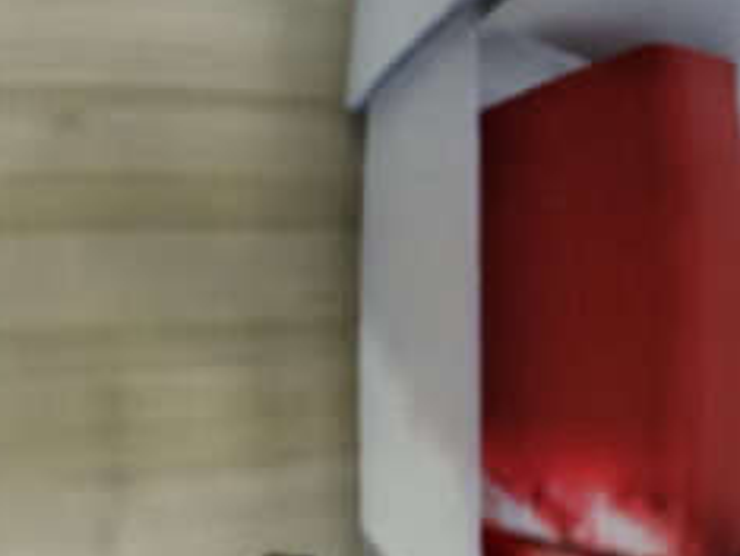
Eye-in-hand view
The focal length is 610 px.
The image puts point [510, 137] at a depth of 103 millimeters.
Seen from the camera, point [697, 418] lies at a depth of 70 millimeters.
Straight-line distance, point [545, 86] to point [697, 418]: 59 millimeters.
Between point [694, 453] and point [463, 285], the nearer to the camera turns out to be point [694, 453].
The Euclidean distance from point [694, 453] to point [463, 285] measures 43 millimeters.
